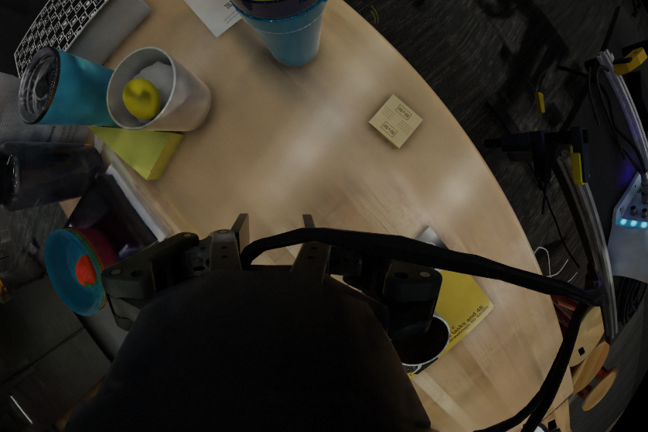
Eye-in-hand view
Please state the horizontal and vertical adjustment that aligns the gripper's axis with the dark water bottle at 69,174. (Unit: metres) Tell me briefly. Move 0.303 meters left and 0.024 meters up.
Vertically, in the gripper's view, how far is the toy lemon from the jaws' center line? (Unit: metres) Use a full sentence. Viewed through the wrist-mounted camera, the toy lemon is displaced vertically from the gripper's boresight by 0.106 meters up.
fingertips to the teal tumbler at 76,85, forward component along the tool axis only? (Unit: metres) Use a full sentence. The remaining forward travel before the fingers are even with the teal tumbler at 76,85 is 0.062 meters.
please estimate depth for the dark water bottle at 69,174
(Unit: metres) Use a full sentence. The dark water bottle at 69,174 has a depth from the camera of 0.312 meters.
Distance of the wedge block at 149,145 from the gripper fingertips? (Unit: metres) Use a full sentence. The Euclidean distance from the gripper fingertips to the wedge block is 0.245 meters.
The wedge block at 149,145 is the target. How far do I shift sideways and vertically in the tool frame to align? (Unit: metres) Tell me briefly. Move 0.176 meters left and 0.054 meters up.
